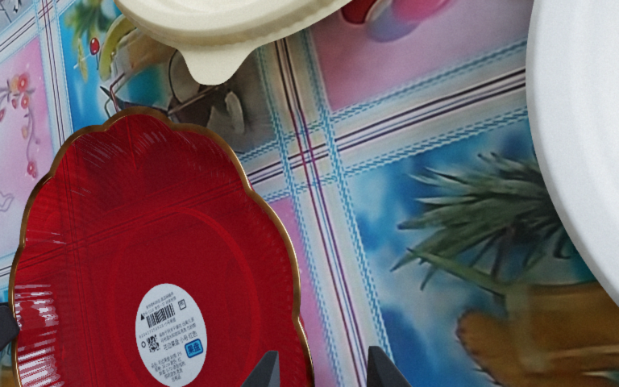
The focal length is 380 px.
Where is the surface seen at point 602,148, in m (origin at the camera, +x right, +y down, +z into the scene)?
(0.052, -0.008, 0.069)

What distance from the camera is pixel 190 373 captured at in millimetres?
162

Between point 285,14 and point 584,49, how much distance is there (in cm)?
6.2

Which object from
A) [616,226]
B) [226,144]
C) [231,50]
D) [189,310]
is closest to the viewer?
[616,226]

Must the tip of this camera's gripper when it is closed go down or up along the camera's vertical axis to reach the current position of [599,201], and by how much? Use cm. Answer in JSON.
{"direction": "up", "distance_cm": 4.7}

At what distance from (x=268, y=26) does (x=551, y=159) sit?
7.0cm

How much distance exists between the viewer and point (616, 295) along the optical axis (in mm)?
63

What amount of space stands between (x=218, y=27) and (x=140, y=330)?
14.3cm

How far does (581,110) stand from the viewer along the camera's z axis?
66 mm

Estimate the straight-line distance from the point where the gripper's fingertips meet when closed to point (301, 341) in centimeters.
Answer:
0.9

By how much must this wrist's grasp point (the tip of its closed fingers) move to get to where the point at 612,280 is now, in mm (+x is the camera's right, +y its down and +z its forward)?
(46, -34, -43)

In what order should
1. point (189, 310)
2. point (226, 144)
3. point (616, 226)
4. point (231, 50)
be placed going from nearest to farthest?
point (616, 226) < point (231, 50) < point (226, 144) < point (189, 310)

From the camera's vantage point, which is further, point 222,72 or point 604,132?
point 222,72

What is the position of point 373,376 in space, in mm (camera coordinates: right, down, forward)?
(15, 44, 92)

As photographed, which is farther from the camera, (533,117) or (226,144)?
(226,144)

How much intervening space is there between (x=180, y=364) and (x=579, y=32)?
6.85 inches

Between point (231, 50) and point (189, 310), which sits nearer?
point (231, 50)

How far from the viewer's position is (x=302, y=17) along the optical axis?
93 millimetres

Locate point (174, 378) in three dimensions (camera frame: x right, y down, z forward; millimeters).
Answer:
(-59, 80, 166)

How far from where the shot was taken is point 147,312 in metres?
0.176

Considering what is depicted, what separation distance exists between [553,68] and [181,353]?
0.541 ft

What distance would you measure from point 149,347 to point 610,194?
0.179 metres

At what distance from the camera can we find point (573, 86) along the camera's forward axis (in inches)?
2.61

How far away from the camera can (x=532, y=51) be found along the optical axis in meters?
0.070

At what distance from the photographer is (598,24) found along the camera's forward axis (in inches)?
2.75

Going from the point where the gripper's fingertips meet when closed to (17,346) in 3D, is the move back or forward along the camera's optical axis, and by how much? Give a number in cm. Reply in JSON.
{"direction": "forward", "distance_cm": 7.8}

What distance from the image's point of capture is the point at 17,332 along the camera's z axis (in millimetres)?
179
